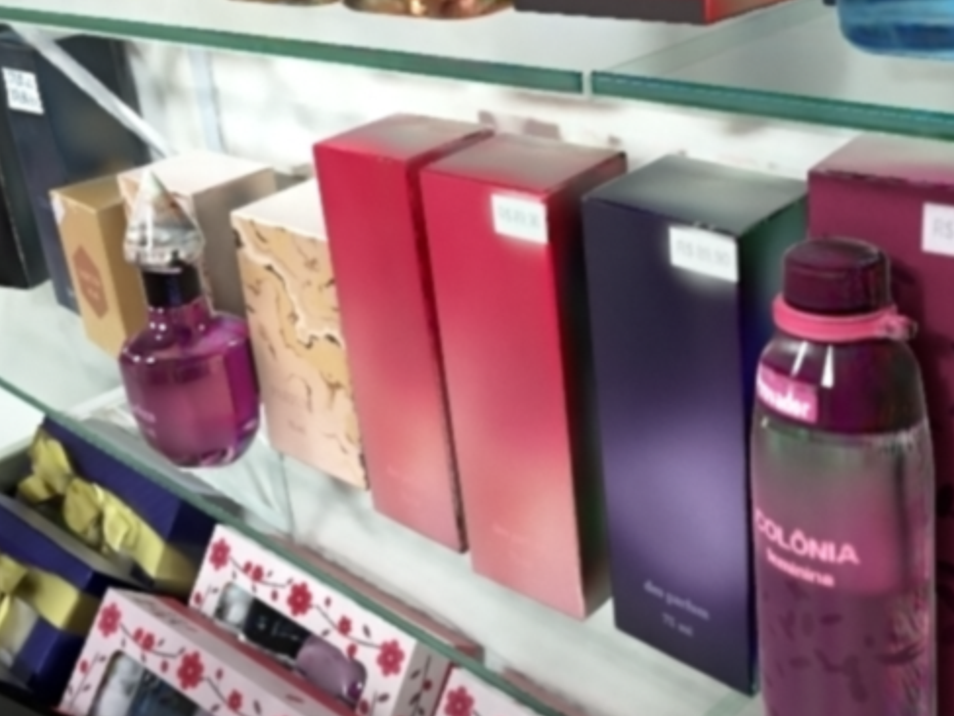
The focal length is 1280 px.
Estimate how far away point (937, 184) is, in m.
0.31
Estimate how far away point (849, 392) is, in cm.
30.2
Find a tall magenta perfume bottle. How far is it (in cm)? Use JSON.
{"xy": [876, 501], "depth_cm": 30.8}
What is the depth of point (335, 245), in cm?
47.5
